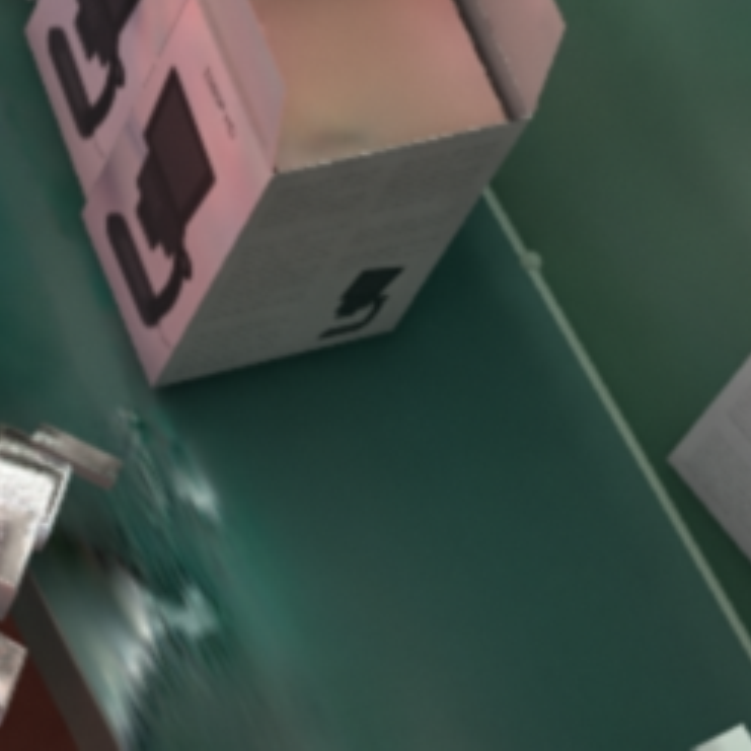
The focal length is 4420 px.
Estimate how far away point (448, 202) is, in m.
2.270
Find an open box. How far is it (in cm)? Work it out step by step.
Pixel: (299, 92)
Edges: (179, 15), (522, 130)
Span in pixels = sqrt((522 - 179)**2 + (130 - 15)**2) = 362 px
Physical span ~ 18.1 cm
Depth = focal length * physical span / span in pixels = 4420 * 18.1 / 362 = 221.0 cm
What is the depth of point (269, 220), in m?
2.204
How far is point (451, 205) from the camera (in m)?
2.276
